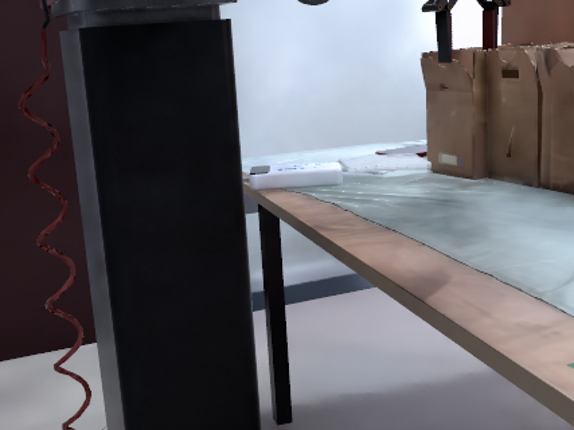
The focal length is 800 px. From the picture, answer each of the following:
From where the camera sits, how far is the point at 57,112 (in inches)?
76.36

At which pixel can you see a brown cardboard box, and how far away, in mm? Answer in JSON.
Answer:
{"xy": [455, 120], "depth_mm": 1261}

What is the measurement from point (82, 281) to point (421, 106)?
108.2 cm

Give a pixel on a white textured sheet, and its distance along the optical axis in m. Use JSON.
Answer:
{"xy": [386, 161], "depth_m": 1.269}

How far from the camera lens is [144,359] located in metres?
0.85

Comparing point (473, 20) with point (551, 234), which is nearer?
point (551, 234)

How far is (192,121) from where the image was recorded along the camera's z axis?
0.83 m

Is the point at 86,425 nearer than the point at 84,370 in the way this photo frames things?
Yes

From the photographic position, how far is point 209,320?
0.88m

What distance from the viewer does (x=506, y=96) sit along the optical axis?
1.19 metres

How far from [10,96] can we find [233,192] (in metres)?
1.22

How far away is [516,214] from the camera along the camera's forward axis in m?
1.02

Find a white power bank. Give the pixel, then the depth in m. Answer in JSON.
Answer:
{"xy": [321, 171], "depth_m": 1.259}

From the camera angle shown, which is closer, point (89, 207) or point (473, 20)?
point (89, 207)

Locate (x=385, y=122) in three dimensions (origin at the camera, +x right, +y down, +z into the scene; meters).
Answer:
(0.282, -0.265, 2.320)

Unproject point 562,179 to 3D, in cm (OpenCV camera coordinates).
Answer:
(37.9, -4.9, 111.7)

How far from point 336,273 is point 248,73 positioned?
639mm

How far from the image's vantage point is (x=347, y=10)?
7.246 ft

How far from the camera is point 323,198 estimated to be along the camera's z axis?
1170 millimetres

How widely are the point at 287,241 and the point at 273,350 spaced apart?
727 mm
